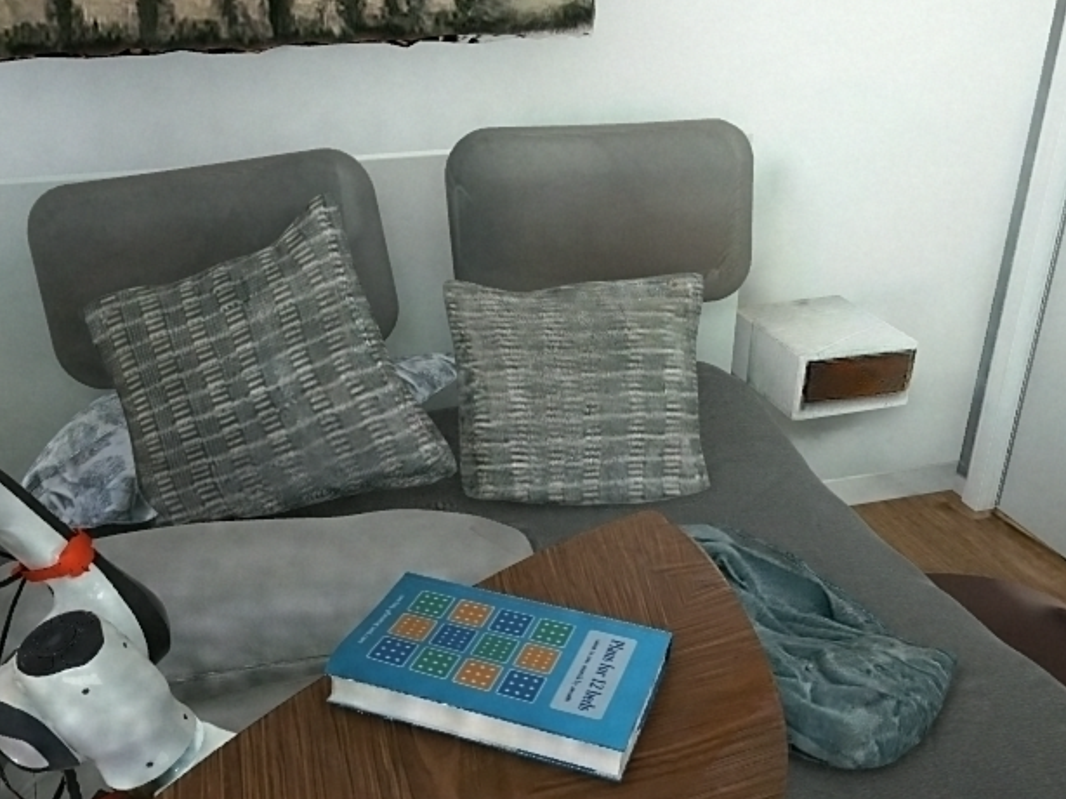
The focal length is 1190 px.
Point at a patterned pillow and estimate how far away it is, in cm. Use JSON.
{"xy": [304, 400], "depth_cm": 198.1}
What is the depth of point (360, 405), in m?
1.999
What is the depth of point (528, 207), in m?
2.317
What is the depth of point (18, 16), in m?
2.098
